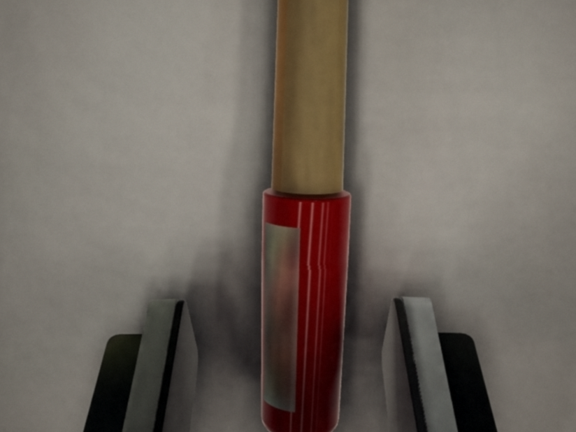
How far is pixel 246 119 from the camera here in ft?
0.38

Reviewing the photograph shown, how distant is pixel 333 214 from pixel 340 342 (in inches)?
0.99

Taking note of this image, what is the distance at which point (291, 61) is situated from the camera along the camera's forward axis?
10.2 centimetres

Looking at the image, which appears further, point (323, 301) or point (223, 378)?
point (223, 378)

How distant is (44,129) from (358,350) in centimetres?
7.7

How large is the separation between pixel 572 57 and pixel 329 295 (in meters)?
0.06

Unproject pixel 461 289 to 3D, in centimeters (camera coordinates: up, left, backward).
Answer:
(-1.5, -3.5, -12.3)

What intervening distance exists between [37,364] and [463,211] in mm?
94

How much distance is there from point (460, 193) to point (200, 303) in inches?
2.24

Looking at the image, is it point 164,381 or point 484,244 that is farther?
point 484,244

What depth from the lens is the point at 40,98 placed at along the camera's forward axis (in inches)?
4.62

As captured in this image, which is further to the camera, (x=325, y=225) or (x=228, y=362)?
(x=228, y=362)

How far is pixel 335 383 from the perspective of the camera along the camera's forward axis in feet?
0.37

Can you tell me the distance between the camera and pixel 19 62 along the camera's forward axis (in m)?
0.12

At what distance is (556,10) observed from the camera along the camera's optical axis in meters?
0.11

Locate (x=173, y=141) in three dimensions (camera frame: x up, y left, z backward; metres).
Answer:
(0.015, 0.022, -0.118)

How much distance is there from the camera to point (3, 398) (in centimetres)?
13.2

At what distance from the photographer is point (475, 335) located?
0.12 m

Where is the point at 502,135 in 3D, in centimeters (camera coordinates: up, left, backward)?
(1.5, -4.1, -11.6)

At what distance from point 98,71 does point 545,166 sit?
3.46 inches

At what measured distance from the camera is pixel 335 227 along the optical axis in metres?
0.11
